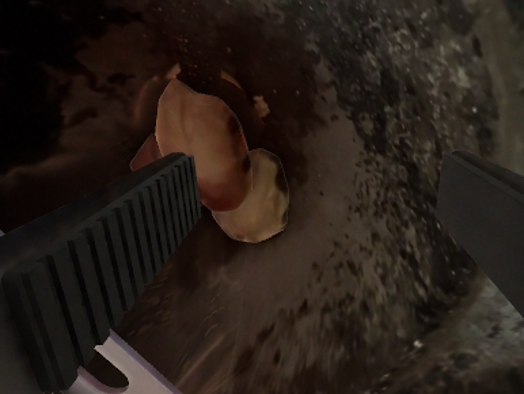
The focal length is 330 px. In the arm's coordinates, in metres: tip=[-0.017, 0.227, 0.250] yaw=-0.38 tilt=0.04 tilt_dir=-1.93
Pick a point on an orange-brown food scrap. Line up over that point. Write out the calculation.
Orange-brown food scrap: at (220, 143)
Going straight down, the gripper lands at: (314, 99)
Offset right in the picture ≈ -0.088 m
Offset up in the picture ≈ -0.037 m
Picture right, in the arm's axes = (cos(yaw), sin(yaw)) = (cos(-0.38), sin(-0.38)) = (0.929, -0.371)
Picture up, in the arm's axes = (-sin(yaw), cos(yaw)) = (0.371, 0.929)
Move = offset right × picture right + offset up × picture up = -0.088 × (0.929, -0.371) + (-0.037) × (0.371, 0.929) = (-0.095, -0.002) m
New position = tip + move = (-0.017, 0.227) + (-0.095, -0.002) = (-0.112, 0.225) m
Distance to move = √((-0.095)² + (-0.002)²) = 0.095 m
Lined up before moving (within 0.02 m)? 0.095 ≥ 0.02, so no
